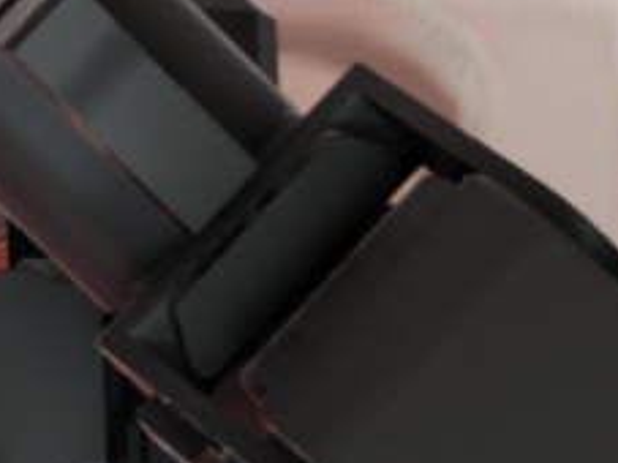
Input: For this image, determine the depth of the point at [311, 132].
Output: I'd estimate 724 mm.
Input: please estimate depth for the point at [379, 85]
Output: The depth is 723 mm.
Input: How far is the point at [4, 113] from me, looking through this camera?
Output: It's 723 mm away.
